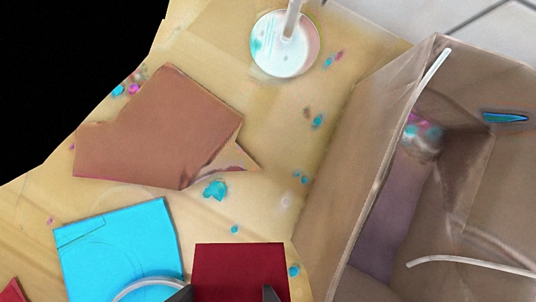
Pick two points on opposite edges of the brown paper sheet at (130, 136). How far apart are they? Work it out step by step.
True span: about 14.0 cm
Edges: (73, 152), (234, 110)
Span in the image = sqrt((234 - 73)^2 + (152 - 110)^2) = 166 px
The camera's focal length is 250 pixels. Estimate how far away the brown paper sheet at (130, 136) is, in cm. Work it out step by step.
Depth = focal length * true span / span in the image = 250 * 14.0 / 166 = 21.1 cm
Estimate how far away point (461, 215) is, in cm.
15.9
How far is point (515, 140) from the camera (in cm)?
14.5
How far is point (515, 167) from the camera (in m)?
0.139
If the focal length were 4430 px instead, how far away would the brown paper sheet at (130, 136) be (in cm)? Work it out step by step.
Depth = focal length * true span / span in the image = 4430 * 14.0 / 166 = 373.6 cm
